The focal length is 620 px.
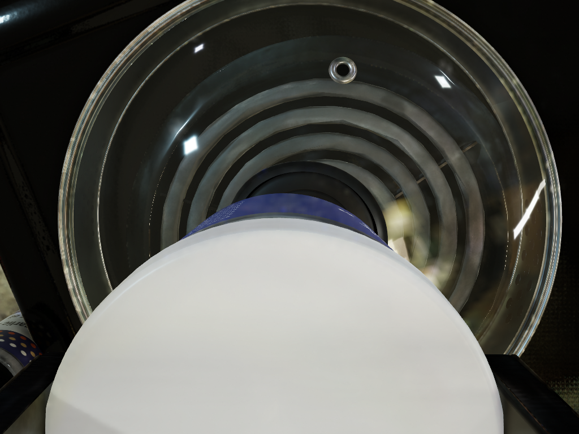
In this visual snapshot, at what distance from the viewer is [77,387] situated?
8.5 centimetres

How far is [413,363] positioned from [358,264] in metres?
0.02

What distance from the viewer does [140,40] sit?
0.25m

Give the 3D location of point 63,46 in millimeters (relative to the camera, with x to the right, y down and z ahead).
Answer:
(-103, -77, 284)

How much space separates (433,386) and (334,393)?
0.53 inches

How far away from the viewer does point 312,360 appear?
8.4 cm

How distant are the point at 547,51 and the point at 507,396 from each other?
0.23 m

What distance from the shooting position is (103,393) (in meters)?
0.09

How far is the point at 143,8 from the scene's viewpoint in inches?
11.03

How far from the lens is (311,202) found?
139mm

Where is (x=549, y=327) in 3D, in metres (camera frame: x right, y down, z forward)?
(0.123, 0.052, 0.296)

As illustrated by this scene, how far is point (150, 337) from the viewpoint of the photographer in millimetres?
84

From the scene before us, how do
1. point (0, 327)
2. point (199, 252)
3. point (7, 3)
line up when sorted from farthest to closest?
1. point (0, 327)
2. point (7, 3)
3. point (199, 252)

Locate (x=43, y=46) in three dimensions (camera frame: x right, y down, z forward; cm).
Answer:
(-11.1, -7.7, 28.3)

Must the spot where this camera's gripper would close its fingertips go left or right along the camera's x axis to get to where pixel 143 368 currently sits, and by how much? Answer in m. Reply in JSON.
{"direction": "left", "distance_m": 0.018}

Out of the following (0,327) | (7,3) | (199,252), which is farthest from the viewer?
(0,327)

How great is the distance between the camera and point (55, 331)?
294 mm

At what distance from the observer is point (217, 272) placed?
8.3 centimetres

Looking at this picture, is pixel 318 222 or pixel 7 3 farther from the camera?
pixel 7 3

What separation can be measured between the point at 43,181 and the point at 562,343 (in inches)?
10.10

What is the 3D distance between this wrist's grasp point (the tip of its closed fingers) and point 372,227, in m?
0.10

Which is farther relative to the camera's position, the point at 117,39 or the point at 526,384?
the point at 117,39

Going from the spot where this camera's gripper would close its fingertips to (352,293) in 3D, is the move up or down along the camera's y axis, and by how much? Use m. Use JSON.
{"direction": "up", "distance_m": 0.022}

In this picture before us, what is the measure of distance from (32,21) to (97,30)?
28 mm

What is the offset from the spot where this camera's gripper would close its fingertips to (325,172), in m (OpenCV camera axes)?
(0.014, -0.047, 0.094)

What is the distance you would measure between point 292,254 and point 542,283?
0.20 metres
